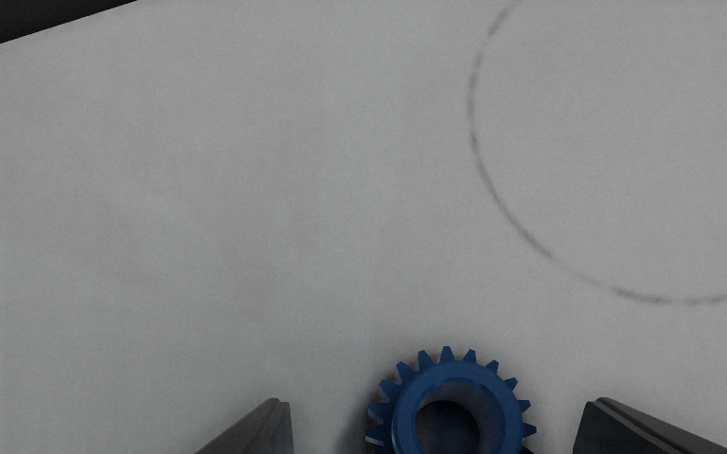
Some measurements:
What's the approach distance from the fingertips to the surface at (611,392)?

The gripper's remaining advance to be level with the surface at (611,392) is 1.3 centimetres.

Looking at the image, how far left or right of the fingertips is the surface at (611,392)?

The lateral offset of the surface at (611,392) from the gripper fingertips is 2.7 centimetres to the right.

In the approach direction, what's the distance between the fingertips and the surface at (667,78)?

In the gripper's forward direction, the gap from the tips to the surface at (667,78) measures 5.6 centimetres.

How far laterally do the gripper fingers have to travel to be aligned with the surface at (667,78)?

Seen from the wrist camera, the surface at (667,78) is offset from the fingertips by 4.1 centimetres to the right.

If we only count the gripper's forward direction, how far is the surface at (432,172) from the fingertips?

The approach-axis offset between the TCP and the surface at (432,172) is 4.2 centimetres.

